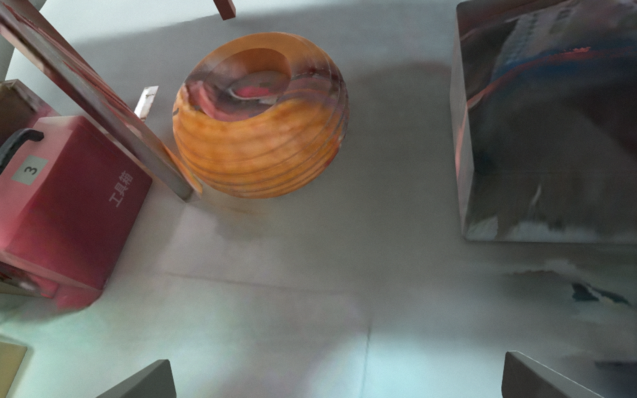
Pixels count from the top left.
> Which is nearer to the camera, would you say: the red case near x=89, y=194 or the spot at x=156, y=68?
The red case near x=89, y=194, by the look of it.
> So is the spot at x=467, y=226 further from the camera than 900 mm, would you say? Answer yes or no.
no
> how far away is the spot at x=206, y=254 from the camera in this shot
Maybe 760 mm.
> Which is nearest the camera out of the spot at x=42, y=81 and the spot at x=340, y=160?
The spot at x=340, y=160 is closest.
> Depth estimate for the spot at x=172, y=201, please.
Around 838 mm.
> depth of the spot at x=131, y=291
Its depth is about 759 mm.
